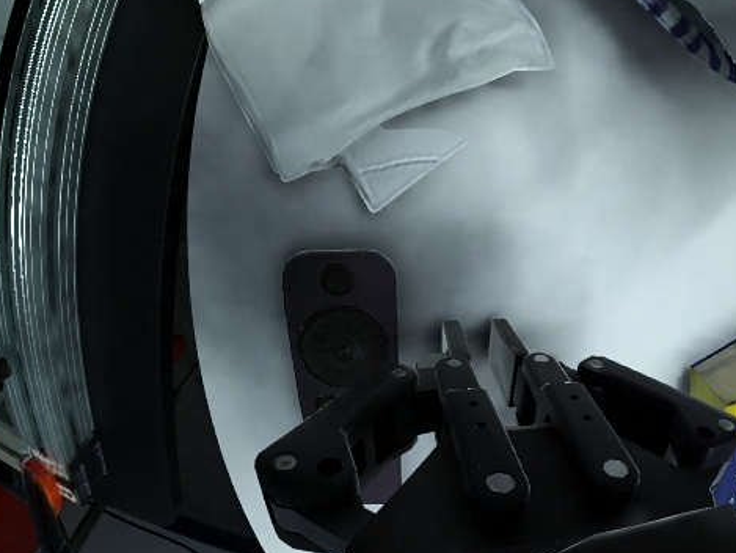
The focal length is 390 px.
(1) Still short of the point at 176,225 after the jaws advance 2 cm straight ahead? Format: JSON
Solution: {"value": false}
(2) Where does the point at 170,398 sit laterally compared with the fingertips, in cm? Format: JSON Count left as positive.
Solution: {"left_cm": 16.1}
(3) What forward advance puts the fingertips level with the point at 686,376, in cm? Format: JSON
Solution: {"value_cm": 0.5}
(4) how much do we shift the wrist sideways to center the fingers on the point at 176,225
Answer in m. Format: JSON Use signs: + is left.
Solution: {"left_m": 0.135}
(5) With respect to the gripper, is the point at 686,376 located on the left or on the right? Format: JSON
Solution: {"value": "right"}
